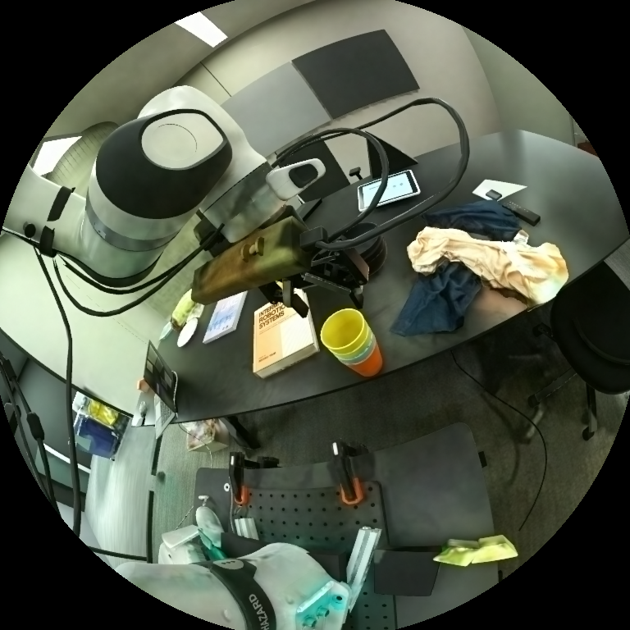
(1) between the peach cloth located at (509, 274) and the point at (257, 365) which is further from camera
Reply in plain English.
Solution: The farther one is the point at (257, 365).
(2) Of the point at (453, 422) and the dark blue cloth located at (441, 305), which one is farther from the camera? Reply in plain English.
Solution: the point at (453, 422)
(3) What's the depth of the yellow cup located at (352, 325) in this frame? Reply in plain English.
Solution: Around 403 mm.
